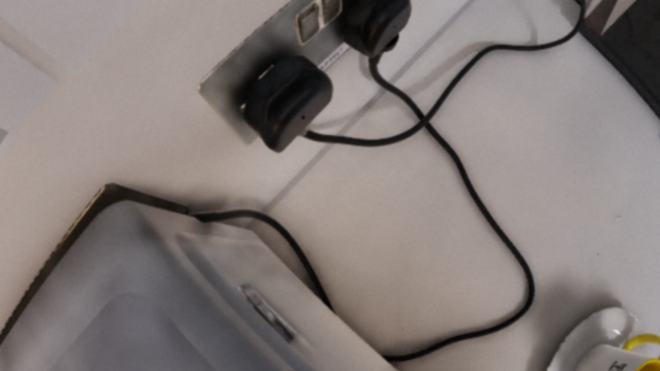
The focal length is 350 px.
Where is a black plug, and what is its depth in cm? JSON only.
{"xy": [290, 109], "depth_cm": 17.6}
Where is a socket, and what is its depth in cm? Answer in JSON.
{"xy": [246, 58], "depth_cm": 15.1}
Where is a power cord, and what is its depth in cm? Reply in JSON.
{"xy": [582, 3], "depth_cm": 32.0}
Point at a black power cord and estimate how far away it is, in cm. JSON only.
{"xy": [504, 325], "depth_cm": 32.0}
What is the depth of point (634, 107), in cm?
37.8
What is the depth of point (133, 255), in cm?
11.8
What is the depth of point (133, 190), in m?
0.149
